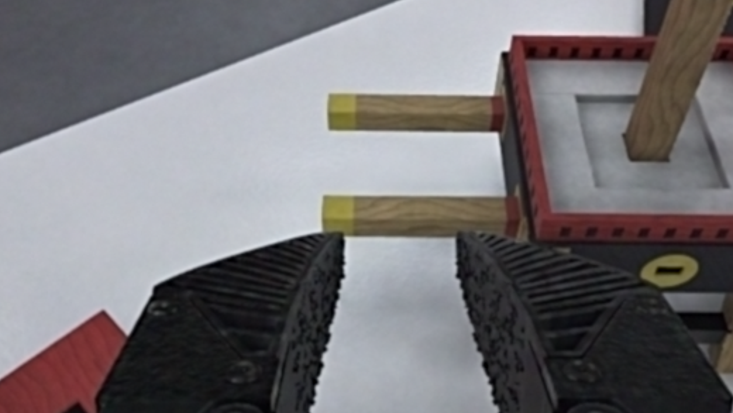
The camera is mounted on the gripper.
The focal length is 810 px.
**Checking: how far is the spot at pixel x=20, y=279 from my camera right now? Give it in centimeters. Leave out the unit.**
39.9

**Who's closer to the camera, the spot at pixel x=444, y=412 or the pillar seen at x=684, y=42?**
pillar seen at x=684, y=42

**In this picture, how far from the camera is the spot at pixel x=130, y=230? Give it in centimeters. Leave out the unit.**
41.8

